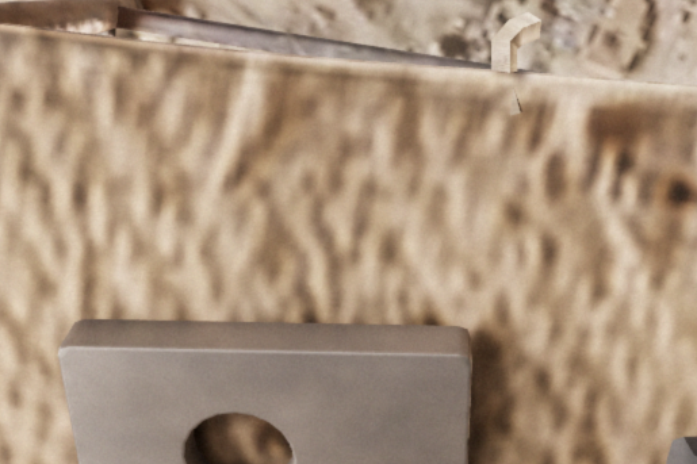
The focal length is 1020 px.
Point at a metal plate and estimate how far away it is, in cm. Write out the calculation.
Location: (343, 418)
Opposite edges: (73, 432), (468, 443)
Size in the image = sqrt((468 - 73)^2 + (443 - 432)^2) = 395 px
Actual size ≈ 3.8 cm
Depth = focal length * actual size / size in the image = 1020 * 3.8 / 395 = 9.8 cm
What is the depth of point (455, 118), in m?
0.09
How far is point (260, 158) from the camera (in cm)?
9.3
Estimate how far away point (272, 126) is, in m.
0.09
